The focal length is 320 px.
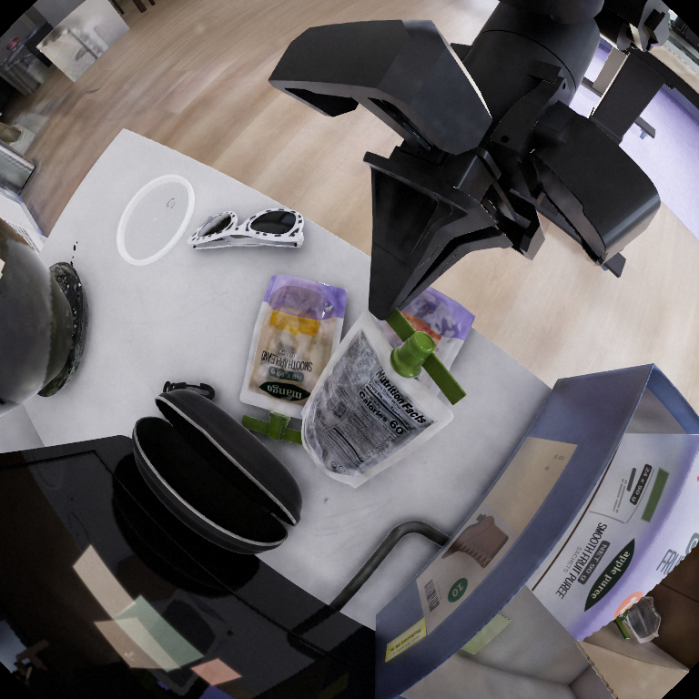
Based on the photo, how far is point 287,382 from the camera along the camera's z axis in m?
0.255

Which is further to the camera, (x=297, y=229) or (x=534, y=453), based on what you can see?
(x=297, y=229)

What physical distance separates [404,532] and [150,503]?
20.4 centimetres

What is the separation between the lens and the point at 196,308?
28.9 centimetres

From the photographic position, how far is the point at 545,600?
0.450ft

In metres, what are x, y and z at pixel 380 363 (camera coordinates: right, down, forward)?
(0.017, 0.008, 0.174)

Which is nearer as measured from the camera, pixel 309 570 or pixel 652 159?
pixel 309 570

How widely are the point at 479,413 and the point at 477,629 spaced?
0.169 meters

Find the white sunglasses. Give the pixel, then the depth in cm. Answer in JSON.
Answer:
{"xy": [286, 232], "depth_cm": 25.9}

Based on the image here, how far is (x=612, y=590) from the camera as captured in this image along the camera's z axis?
9.7 centimetres

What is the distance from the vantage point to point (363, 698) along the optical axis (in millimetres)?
125

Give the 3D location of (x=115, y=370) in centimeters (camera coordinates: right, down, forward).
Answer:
(-26.3, 2.4, 29.6)

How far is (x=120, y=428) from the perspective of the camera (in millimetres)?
289

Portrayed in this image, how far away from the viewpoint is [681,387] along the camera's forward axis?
0.709 meters

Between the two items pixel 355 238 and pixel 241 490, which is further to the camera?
pixel 355 238

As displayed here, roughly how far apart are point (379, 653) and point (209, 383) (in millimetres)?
273

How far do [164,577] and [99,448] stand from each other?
0.121 meters

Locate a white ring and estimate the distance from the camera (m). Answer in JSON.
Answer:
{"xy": [142, 238], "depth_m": 0.308}

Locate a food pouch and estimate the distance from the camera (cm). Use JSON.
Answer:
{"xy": [358, 430], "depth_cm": 19.6}

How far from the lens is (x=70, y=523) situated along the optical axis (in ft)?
0.410
